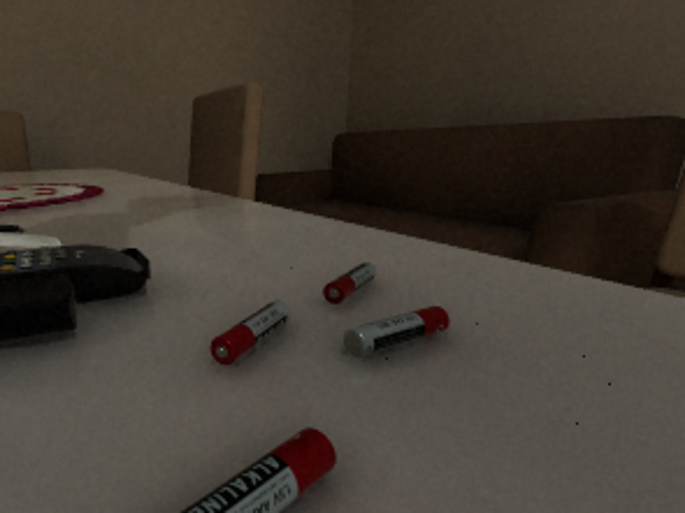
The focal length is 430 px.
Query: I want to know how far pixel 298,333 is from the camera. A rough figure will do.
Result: roughly 17 centimetres
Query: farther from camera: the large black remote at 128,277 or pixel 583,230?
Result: pixel 583,230
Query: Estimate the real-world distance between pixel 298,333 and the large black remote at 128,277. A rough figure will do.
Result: roughly 8 centimetres
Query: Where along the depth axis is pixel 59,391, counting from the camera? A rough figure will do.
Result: roughly 11 centimetres
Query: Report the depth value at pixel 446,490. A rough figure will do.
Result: roughly 10 centimetres
